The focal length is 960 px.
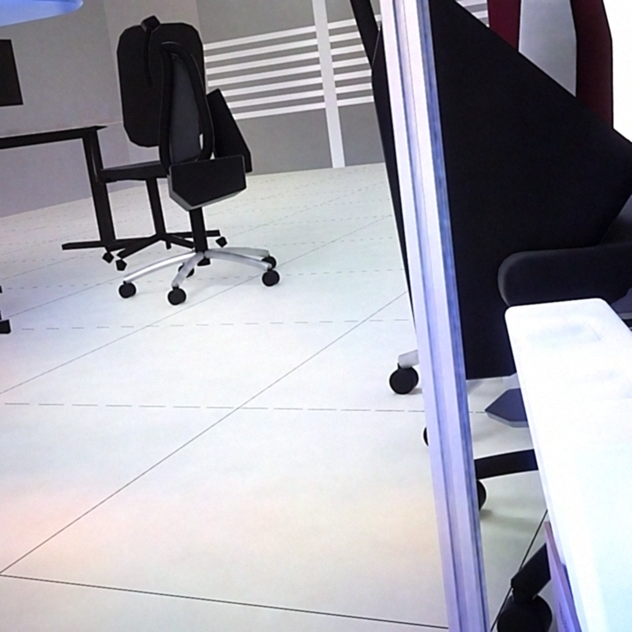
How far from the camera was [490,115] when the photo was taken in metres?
1.073

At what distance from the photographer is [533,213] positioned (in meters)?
1.080

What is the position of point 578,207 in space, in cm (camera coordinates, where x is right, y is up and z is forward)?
(28.9, 11.9, 105.8)

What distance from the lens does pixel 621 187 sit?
40.81 inches

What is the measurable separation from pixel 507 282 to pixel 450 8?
0.309 metres

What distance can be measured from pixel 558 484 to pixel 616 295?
0.635 meters

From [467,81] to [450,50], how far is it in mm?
38

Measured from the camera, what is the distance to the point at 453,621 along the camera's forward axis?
85.4 centimetres

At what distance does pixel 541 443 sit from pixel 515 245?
59.2cm

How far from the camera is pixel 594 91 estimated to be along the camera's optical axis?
170.5cm

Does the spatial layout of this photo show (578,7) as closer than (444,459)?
No

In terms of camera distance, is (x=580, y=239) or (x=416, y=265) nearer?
(x=416, y=265)

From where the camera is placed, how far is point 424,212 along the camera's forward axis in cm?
77.7

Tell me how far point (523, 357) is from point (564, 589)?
0.172 metres

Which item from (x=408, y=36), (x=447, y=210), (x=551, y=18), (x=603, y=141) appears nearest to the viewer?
(x=408, y=36)

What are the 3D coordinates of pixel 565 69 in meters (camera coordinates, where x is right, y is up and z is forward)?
(0.438, 0.432, 1.687)

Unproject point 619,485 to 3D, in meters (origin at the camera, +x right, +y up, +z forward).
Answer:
(0.130, -0.072, 0.411)

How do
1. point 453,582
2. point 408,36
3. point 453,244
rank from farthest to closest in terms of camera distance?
point 453,244 → point 453,582 → point 408,36

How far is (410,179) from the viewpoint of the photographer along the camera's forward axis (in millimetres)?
769

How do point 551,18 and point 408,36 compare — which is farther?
point 551,18

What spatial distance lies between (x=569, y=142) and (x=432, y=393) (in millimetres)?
390

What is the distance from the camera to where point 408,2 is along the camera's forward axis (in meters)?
0.734

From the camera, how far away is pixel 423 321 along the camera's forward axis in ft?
2.608
